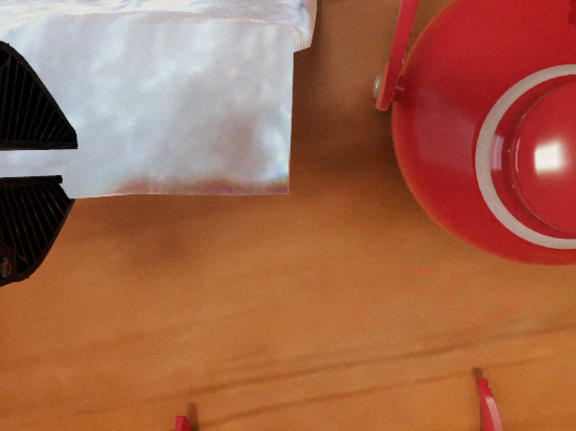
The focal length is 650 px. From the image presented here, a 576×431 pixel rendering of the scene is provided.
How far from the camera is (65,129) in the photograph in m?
0.18

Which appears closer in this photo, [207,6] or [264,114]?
[264,114]

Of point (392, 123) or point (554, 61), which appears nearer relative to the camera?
point (554, 61)

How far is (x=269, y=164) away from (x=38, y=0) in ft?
0.39

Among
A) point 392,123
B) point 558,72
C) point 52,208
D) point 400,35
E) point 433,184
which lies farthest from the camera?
point 392,123

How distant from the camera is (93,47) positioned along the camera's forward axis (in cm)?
18.9

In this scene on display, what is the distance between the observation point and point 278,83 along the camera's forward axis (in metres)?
0.19

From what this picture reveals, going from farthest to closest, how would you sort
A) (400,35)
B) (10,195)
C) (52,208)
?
1. (400,35)
2. (52,208)
3. (10,195)

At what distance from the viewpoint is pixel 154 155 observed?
0.19 m

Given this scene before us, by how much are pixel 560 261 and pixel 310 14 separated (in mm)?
139

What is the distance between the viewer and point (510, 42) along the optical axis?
24.6cm

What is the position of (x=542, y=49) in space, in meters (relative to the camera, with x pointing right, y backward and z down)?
(0.093, -0.240, -0.061)

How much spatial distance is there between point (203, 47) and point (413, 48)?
12.8 cm

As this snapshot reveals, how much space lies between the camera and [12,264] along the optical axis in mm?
154

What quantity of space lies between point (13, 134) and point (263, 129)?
6.7cm

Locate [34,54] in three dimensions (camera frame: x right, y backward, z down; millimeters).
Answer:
(-73, -190, -47)

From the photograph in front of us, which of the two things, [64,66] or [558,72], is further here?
[558,72]

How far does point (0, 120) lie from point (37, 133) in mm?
19

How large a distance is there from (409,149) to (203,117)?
11.2 cm

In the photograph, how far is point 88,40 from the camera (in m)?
0.19

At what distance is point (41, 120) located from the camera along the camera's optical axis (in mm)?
170

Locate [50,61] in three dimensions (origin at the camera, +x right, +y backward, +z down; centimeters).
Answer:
(-6.9, -19.0, -4.4)

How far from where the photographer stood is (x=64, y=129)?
0.606 feet
